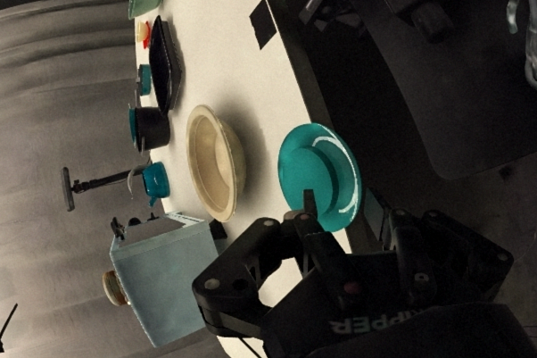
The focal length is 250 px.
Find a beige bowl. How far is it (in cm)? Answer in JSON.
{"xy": [204, 150], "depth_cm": 36.3}
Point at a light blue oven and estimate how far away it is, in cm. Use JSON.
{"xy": [140, 256], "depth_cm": 30.1}
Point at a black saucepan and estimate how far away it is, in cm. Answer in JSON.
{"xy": [147, 123], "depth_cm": 50.7}
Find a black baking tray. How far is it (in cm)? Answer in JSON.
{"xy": [165, 63], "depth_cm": 51.3}
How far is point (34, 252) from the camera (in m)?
0.598
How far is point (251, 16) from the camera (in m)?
0.237
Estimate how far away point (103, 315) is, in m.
0.743
